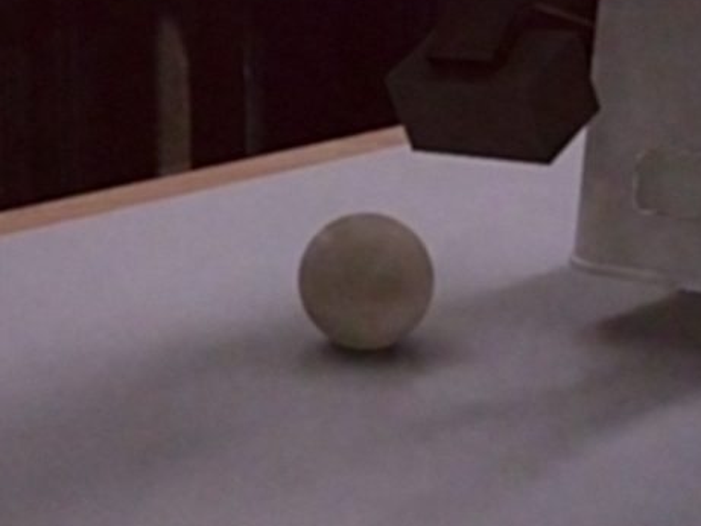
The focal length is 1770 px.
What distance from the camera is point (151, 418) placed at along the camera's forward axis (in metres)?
0.457

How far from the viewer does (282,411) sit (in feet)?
1.527

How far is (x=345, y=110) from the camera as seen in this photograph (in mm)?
2331

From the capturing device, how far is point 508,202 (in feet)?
2.363

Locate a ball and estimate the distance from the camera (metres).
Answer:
(368, 294), 0.498 metres

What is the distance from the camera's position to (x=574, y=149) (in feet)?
2.745

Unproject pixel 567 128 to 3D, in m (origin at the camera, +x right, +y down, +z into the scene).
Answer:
(0.052, -0.032, 0.422)

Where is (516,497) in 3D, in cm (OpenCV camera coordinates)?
(3.8, 5.4, 41.0)

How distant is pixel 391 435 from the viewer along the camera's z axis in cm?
44.9

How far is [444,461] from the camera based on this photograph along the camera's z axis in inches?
17.00

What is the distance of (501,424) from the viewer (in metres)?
0.458
